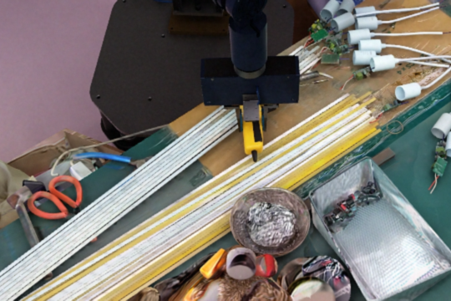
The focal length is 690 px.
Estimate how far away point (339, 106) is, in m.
1.30
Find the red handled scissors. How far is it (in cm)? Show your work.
Position in the image: (35, 196)
Edges: (31, 196), (82, 198)
Apparent span = √((82 − 31)² + (198 − 196)²) = 51 px
True span ≈ 9.3 cm
Depth = focal length × true span ÷ apparent span = 690 × 9.3 ÷ 51 = 125.8 cm
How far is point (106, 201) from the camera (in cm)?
119.4
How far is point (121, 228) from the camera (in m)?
1.18
